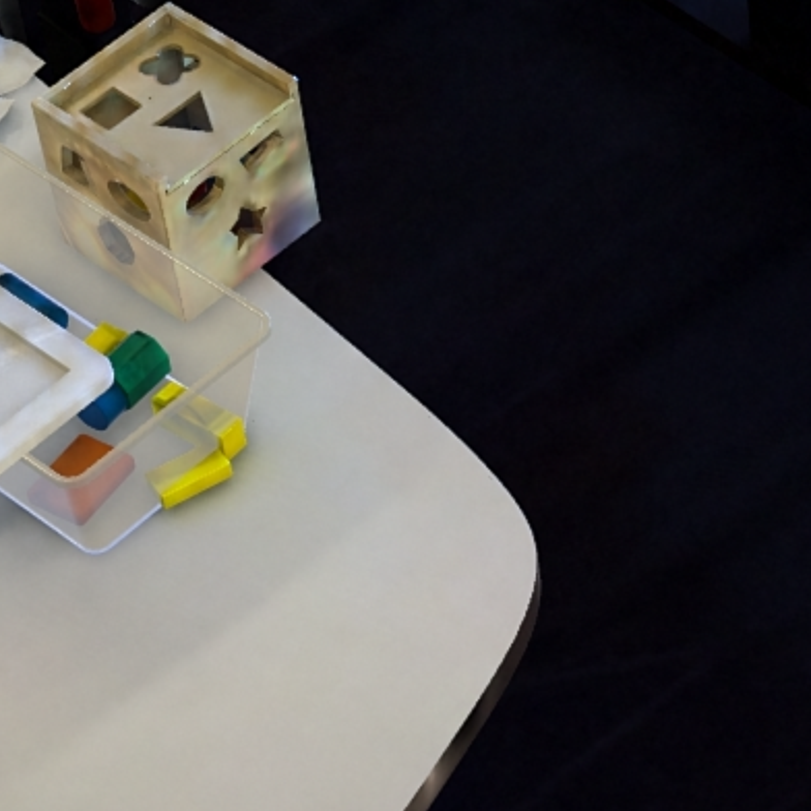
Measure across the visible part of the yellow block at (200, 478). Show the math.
Actual size: about 5.6 cm
Edges: (163, 507), (227, 459)
Size in the image = sqrt((227 - 163)^2 + (507 - 459)^2) = 80 px
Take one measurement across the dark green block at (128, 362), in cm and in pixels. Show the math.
Actual size: about 4.0 cm
Edges: (114, 347), (152, 388)
Size in the image = sqrt((152 - 114)^2 + (388 - 347)^2) = 56 px
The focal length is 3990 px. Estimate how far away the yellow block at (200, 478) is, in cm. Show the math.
Depth = focal length * actual size / size in the image = 3990 * 5.6 / 80 = 279.3 cm
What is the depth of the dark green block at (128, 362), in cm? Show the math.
Depth = focal length * actual size / size in the image = 3990 * 4.0 / 56 = 285.0 cm
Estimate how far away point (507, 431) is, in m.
3.83
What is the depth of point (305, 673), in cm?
267.9
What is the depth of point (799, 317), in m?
3.88
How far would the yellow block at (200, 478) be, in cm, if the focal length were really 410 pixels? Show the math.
Depth = focal length * actual size / size in the image = 410 * 5.6 / 80 = 28.7 cm
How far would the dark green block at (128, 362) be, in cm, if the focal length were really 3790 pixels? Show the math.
Depth = focal length * actual size / size in the image = 3790 * 4.0 / 56 = 270.7 cm
